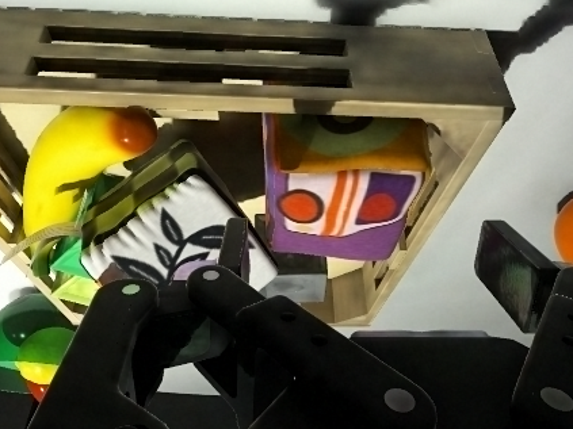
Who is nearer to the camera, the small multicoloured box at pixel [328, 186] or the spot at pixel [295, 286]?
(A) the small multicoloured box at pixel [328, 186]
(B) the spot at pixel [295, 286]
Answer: (A)
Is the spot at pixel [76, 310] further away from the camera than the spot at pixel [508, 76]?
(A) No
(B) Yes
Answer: (B)
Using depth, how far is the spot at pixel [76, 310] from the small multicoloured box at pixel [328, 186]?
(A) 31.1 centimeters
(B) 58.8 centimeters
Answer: (A)
